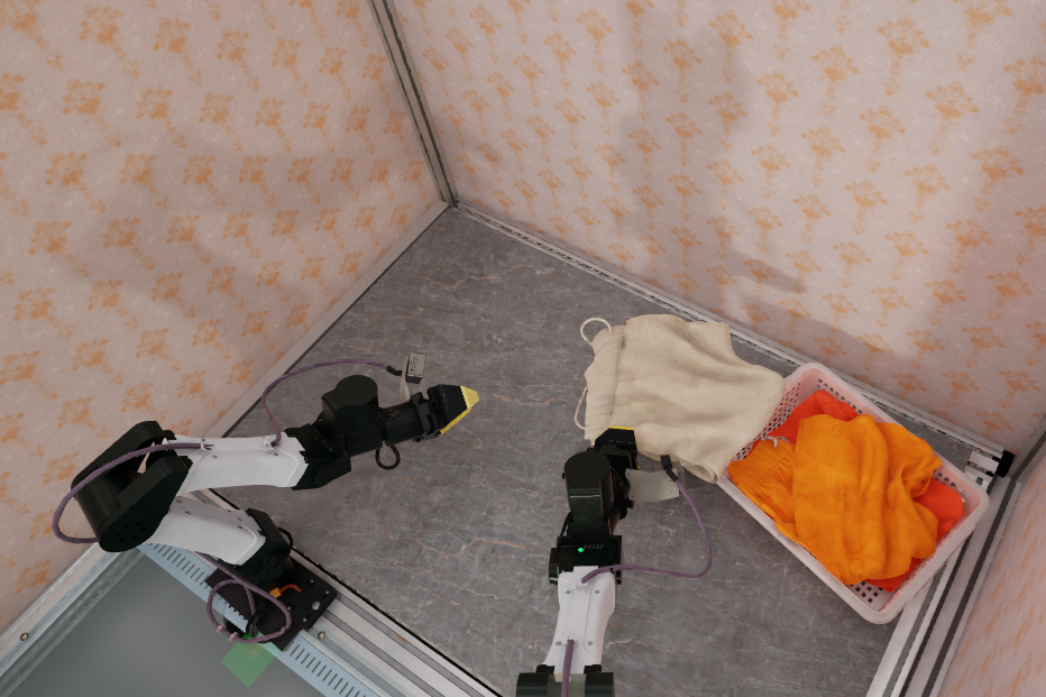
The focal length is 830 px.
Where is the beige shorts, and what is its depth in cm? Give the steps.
Position in the image: (691, 374)
Endpoints: (590, 364), (770, 418)
Size in the image = √((770 − 590)² + (418 − 364)²) = 188 px
True size ≈ 28.8 cm
Distance from the camera = focal length × true size / size in the image = 830 × 28.8 / 188 = 127.1 cm
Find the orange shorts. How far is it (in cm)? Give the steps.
Position in the image: (804, 491)
Endpoints: (798, 428), (918, 557)
Size in the image = √((918 − 798)² + (557 − 428)²) = 176 px
True size ≈ 25.0 cm
Distance from the camera = focal length × true size / size in the image = 830 × 25.0 / 176 = 117.9 cm
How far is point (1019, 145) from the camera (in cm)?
94.4
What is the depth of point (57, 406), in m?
1.209
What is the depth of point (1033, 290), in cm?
109.1
